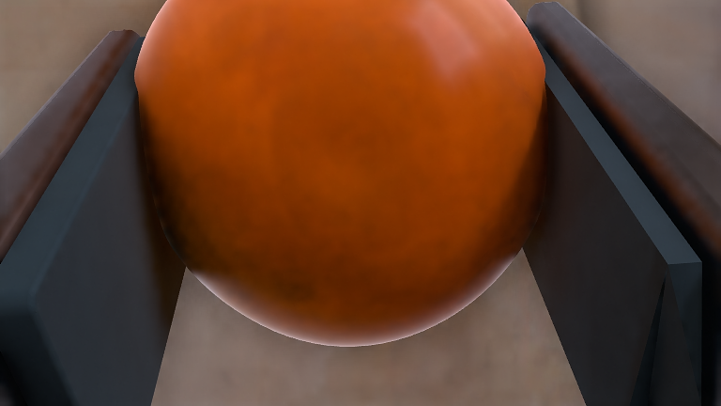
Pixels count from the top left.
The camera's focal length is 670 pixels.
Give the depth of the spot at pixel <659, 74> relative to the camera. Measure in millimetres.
108 mm or so.
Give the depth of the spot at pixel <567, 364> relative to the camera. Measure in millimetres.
114 mm or so.
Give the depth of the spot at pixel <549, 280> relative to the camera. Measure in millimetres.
63 mm or so.
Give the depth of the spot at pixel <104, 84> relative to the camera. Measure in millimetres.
62 mm or so.
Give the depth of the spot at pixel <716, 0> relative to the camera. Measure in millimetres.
107 mm or so.
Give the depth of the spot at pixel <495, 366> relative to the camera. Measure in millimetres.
113 mm or so.
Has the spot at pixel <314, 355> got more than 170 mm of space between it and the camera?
No
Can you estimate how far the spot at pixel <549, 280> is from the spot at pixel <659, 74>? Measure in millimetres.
Approximately 61 mm.
